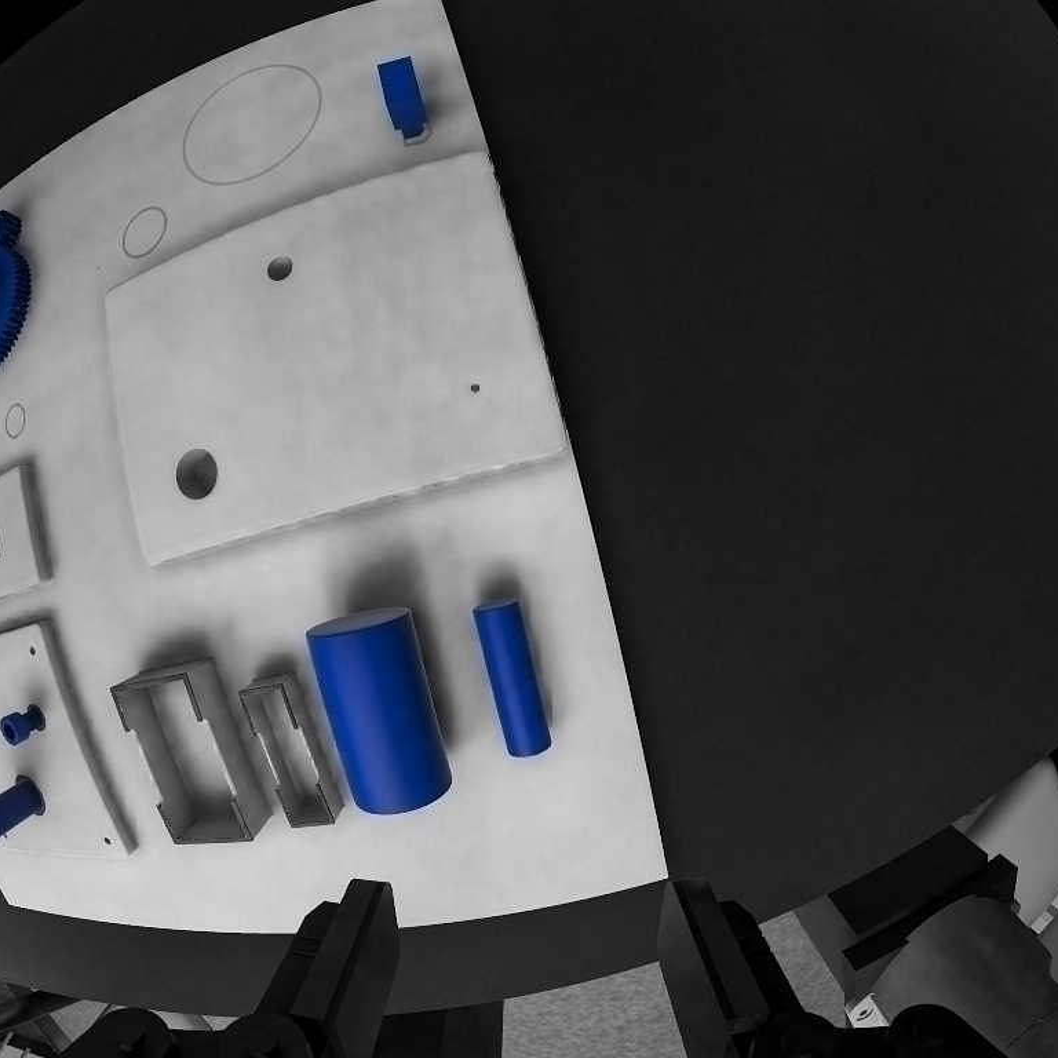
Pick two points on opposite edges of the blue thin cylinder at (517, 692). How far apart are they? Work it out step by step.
Physical size ≈ 5.1 cm
Endpoints: (494, 600), (533, 756)
Apparent size = √((533 − 494)² + (756 − 600)²) = 161 px
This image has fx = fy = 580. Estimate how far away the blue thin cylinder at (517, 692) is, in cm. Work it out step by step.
Distance = focal length × physical size / apparent size = 580 × 5.1 / 161 = 18.4 cm
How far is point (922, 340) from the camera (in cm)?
18.6
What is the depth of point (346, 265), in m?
0.164
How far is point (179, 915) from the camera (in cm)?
19.3
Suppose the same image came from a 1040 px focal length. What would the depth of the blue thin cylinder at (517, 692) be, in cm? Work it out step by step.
Distance = focal length × physical size / apparent size = 1040 × 5.1 / 161 = 32.9 cm
